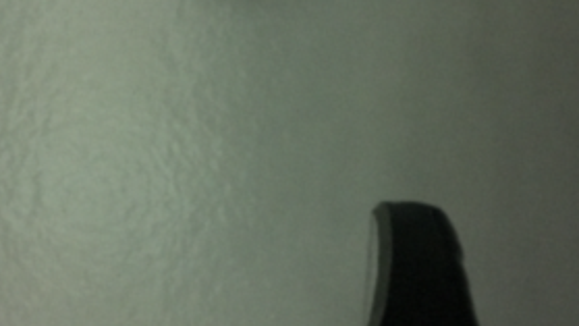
**Question:** I want to know how far the point at (331, 221) is from the point at (351, 295). Give it in cm. Format: JSON
**Answer:** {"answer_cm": 1.6}

**Question:** Estimate how far from the lens the point at (331, 221) is. Give it in cm. Format: JSON
**Answer:** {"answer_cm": 26.2}

**Question:** What distance separates the point at (1, 283) from the camera? Give it in cm. Format: JSON
**Answer:** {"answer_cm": 25.8}

**Question:** Give the depth of the point at (405, 256) relative to the camera. Give it in cm. Format: JSON
**Answer:** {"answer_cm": 10.4}

**Question:** Please tell me the depth of the point at (235, 34) as seen from the camera. Give it in cm. Format: JSON
**Answer:** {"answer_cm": 25.4}

**Question:** Estimate depth: the point at (351, 295). Give it in cm. Format: JSON
**Answer:** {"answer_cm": 26.5}

**Question:** camera to the point at (277, 167) distance pls
Give it in cm. Format: JSON
**Answer:** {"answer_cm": 25.9}

